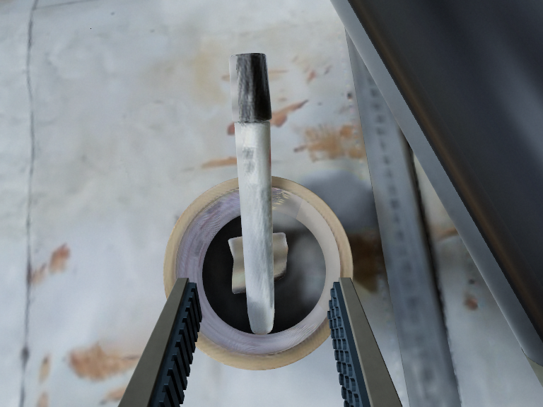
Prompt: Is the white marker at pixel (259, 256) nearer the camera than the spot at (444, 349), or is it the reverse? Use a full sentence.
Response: Between the white marker at pixel (259, 256) and the spot at (444, 349), the one more in the foreground is the white marker at pixel (259, 256).

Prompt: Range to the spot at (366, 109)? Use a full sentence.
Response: From the viewpoint of this photo, the spot at (366, 109) is 21.0cm away.

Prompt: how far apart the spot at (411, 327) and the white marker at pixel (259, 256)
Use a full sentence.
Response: Measured point to point, the spot at (411, 327) and the white marker at pixel (259, 256) are 9.9cm apart.

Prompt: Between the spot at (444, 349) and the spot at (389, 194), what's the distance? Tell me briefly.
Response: The spot at (444, 349) and the spot at (389, 194) are 9.2cm apart.

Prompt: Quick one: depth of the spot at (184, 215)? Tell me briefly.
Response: The spot at (184, 215) appears at a camera distance of 15.0cm.

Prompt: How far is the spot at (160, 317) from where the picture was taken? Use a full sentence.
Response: The range from the camera to the spot at (160, 317) is 9.8cm.

